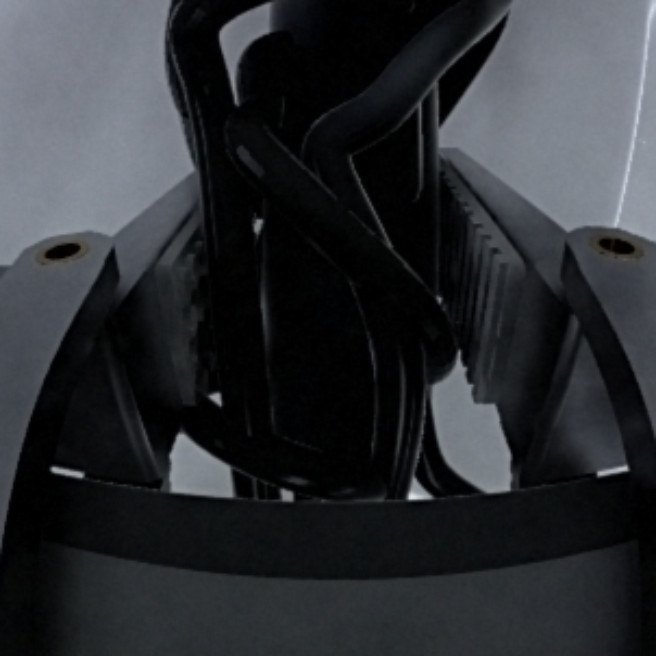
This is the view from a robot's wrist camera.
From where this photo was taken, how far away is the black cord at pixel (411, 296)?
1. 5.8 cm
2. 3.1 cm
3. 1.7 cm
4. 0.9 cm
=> 1
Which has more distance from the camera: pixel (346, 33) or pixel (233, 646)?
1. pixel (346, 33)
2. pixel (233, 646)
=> 1
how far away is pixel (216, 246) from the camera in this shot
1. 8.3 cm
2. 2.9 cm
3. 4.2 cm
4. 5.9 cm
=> 4
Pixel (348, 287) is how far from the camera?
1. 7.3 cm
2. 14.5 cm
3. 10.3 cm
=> 1
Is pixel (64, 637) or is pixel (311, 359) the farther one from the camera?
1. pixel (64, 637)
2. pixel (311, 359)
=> 2
